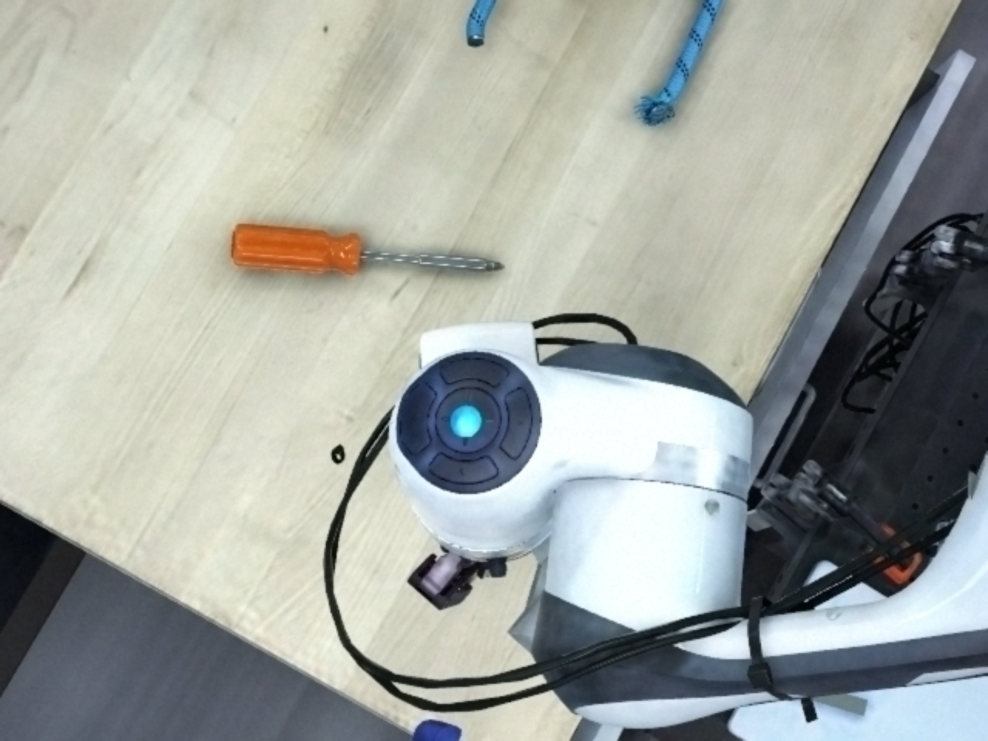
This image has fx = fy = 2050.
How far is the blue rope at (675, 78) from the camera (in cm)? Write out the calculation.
Real span ≈ 9.1 cm
Endpoints: (646, 122), (714, 20)
Span in the image = sqrt((714 - 646)^2 + (122 - 20)^2) = 123 px
Distance = focal length * real span / span in the image = 2050 * 9.1 / 123 = 151.7 cm
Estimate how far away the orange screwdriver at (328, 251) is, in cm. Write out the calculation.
Real span ≈ 19.2 cm
Endpoints: (231, 244), (504, 266)
Span in the image = sqrt((504 - 231)^2 + (266 - 244)^2) = 274 px
Distance = focal length * real span / span in the image = 2050 * 19.2 / 274 = 143.6 cm
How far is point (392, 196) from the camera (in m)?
1.441
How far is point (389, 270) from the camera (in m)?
1.432
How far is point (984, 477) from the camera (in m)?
0.913
